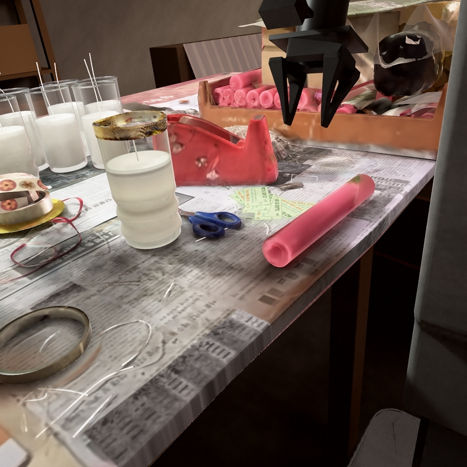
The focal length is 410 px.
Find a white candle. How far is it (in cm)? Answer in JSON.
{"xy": [60, 141], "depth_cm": 77.5}
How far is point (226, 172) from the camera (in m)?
0.65
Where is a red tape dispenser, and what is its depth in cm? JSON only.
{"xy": [222, 160], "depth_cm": 64.6}
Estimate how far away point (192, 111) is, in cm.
104.7
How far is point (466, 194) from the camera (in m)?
0.29
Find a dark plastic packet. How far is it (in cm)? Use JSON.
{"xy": [401, 76], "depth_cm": 74.7}
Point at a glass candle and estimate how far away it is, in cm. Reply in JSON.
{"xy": [129, 148], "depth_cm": 43.4}
